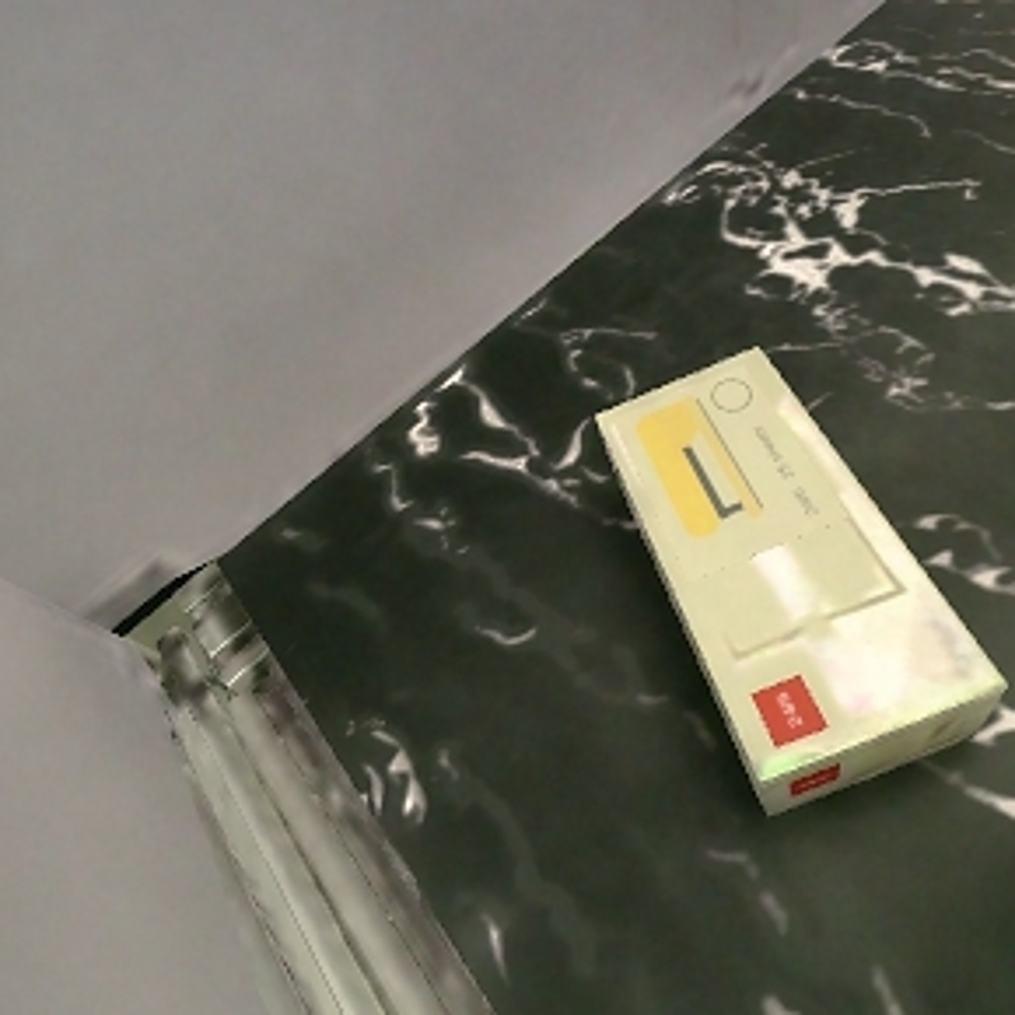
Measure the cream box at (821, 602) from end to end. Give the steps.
Physical size ≈ 11.4 cm
Opposite edges: (715, 364), (895, 769)
Apparent size = √((895 − 715)² + (769 − 364)²) = 443 px
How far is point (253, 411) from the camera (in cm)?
27.4
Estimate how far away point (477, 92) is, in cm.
26.8
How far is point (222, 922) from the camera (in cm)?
21.5
